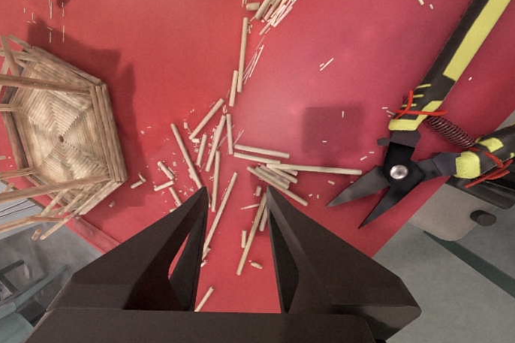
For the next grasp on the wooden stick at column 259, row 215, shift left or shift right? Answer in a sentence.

The side of the gripper that the wooden stick at column 259, row 215 is on is the right.

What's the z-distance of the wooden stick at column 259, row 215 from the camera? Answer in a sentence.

The wooden stick at column 259, row 215 lies at roughly 203 millimeters from the camera.

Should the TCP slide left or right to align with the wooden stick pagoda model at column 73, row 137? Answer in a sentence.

Relative to the gripper, the wooden stick pagoda model is on the left.

